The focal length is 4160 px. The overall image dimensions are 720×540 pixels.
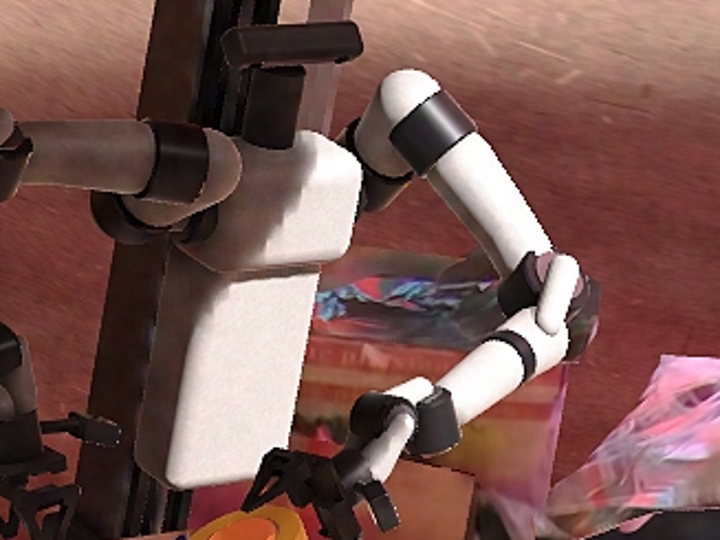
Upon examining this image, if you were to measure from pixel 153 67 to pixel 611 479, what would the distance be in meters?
1.025

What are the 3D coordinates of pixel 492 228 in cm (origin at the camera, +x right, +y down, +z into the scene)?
(14.8, -4.7, 466.0)

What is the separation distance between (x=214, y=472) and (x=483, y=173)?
0.468 metres

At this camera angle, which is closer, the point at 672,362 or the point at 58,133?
the point at 58,133

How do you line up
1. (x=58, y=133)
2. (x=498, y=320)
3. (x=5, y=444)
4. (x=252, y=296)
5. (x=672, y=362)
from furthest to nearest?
(x=672, y=362) → (x=498, y=320) → (x=252, y=296) → (x=58, y=133) → (x=5, y=444)

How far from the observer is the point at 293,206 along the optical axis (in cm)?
463.9

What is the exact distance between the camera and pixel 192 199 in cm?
448.9

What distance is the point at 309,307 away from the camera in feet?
15.608

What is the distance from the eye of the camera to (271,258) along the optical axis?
4651 mm

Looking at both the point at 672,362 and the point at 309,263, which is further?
the point at 672,362

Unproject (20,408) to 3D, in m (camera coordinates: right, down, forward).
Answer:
(-0.332, 0.136, 4.094)

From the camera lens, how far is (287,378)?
477.9 centimetres

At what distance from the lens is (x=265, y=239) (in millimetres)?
4632

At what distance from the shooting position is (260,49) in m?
4.574

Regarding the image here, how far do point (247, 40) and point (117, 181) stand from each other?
0.242 meters

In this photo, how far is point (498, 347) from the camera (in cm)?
453.4

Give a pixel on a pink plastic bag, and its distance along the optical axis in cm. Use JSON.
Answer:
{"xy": [641, 470], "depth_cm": 543.9}

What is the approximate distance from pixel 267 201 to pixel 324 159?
9.4cm
